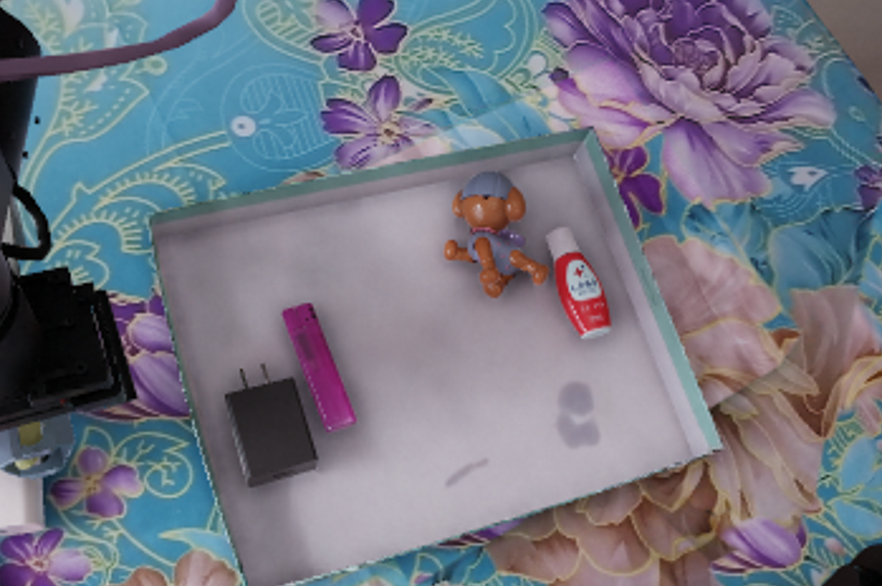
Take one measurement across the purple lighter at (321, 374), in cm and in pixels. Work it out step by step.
Physical size ≈ 8.2 cm
Opposite edges: (295, 306), (342, 429)
Size in the image = √((342 − 295)² + (429 − 306)²) = 132 px
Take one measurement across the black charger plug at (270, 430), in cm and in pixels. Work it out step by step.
Physical size ≈ 5.3 cm
Opposite edges: (258, 386), (284, 477)
Size in the image = √((284 − 258)² + (477 − 386)²) = 95 px
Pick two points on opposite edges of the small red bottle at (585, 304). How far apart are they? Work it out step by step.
Physical size ≈ 5.9 cm
Opposite edges: (561, 255), (601, 335)
Size in the image = √((601 − 561)² + (335 − 255)²) = 89 px
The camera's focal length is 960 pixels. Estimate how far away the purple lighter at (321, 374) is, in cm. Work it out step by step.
Distance = focal length × physical size / size in the image = 960 × 8.2 / 132 = 59.6 cm
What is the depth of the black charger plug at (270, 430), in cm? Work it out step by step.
Distance = focal length × physical size / size in the image = 960 × 5.3 / 95 = 53.6 cm
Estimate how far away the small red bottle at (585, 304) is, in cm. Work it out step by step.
Distance = focal length × physical size / size in the image = 960 × 5.9 / 89 = 63.6 cm
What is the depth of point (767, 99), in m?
0.722
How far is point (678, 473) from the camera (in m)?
0.616
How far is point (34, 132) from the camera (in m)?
0.590
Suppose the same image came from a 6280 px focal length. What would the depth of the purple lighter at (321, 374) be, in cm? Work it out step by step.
Distance = focal length × physical size / size in the image = 6280 × 8.2 / 132 = 390.1 cm
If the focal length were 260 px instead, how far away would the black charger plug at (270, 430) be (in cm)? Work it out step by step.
Distance = focal length × physical size / size in the image = 260 × 5.3 / 95 = 14.5 cm
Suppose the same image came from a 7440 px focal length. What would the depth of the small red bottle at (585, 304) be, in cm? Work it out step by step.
Distance = focal length × physical size / size in the image = 7440 × 5.9 / 89 = 493.2 cm
